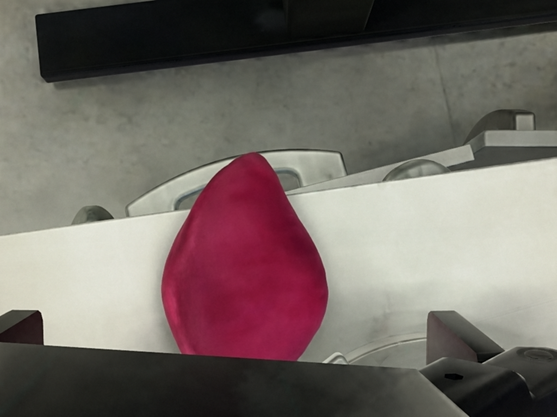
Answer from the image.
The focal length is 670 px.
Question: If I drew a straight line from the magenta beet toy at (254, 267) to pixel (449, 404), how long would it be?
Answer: About 175 millimeters apart.

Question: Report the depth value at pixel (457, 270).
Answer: 255 millimeters from the camera.

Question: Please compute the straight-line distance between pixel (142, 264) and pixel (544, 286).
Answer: Around 153 millimeters.

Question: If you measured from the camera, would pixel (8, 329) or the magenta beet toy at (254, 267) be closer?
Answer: Closer: pixel (8, 329)

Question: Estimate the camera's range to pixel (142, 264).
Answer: That's 255 millimeters.

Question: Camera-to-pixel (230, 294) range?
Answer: 206 millimeters from the camera.

